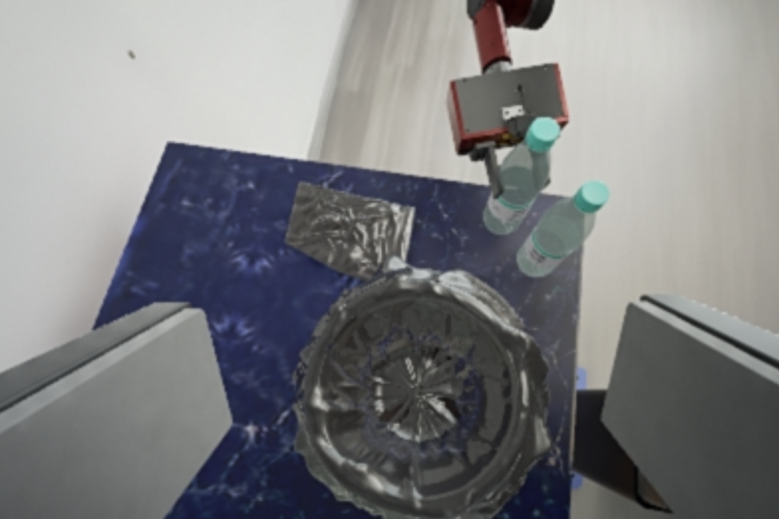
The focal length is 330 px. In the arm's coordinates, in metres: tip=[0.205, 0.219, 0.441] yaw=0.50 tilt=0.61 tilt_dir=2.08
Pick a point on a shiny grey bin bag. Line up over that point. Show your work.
Shiny grey bin bag: pixel (491, 444)
Spot straight below the gripper: (416, 389)
Error right in the image ≈ 0.065 m
Error up in the image ≈ -0.050 m
Image right, in the arm's axes = (cos(yaw), sin(yaw)) = (cos(0.50), sin(0.50)) = (0.878, 0.479)
Image up, in the arm's axes = (-sin(yaw), cos(yaw)) = (-0.479, 0.878)
Move = error right × image right + error up × image up = 0.065 × (0.878, 0.479) + (-0.050) × (-0.479, 0.878) = (0.081, -0.013) m
Target = tip + move = (0.205, 0.219) + (0.081, -0.013) = (0.286, 0.206) m
Length of the move = √(0.081² + (-0.013)²) = 0.082 m
Lined up before moving (within 0.02 m)? 0.082 ≥ 0.02, so no
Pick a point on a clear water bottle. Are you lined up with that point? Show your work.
Clear water bottle: pixel (525, 173)
Spot straight below the gripper: (416, 389)
Error right in the image ≈ 0.139 m
Error up in the image ≈ 0.256 m
Image right, in the arm's axes = (cos(yaw), sin(yaw)) = (cos(0.50), sin(0.50)) = (0.878, 0.479)
Image up, in the arm's axes = (-sin(yaw), cos(yaw)) = (-0.479, 0.878)
Move = error right × image right + error up × image up = 0.139 × (0.878, 0.479) + 0.256 × (-0.479, 0.878) = (-0.001, 0.291) m
Target = tip + move = (0.205, 0.219) + (-0.001, 0.291) = (0.204, 0.510) m
Length of the move = √((-0.001)² + 0.291²) = 0.291 m
Lined up (within 0.02 m)? 0.291 ≥ 0.02, so no
